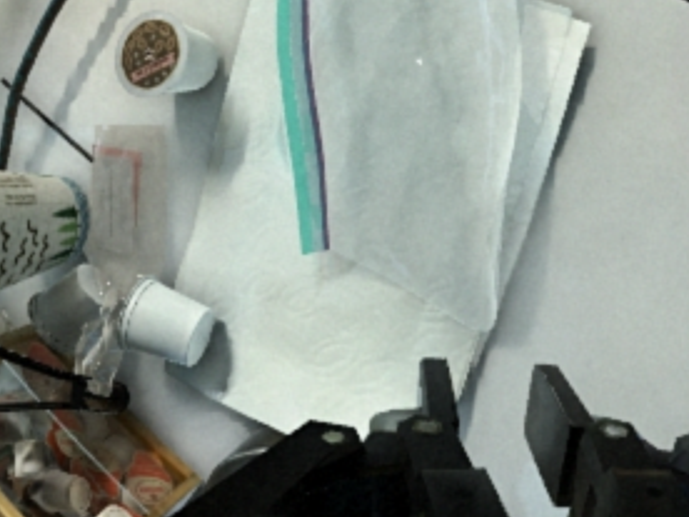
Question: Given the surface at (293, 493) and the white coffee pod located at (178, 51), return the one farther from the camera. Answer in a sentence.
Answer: The white coffee pod located at (178, 51) is further.

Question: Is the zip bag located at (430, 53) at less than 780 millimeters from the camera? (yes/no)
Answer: yes

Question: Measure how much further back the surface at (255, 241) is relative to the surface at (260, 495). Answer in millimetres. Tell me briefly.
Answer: Just about 273 millimeters.

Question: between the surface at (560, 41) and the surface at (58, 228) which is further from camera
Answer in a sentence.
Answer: The surface at (58, 228) is deeper.

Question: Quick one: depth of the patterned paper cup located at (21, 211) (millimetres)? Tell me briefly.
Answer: 339 millimeters.

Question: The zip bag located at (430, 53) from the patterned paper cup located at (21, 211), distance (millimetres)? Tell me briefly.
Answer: Best guess: 247 millimeters.

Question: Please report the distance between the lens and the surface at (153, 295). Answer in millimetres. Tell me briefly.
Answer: Roughly 362 millimeters from the viewpoint.

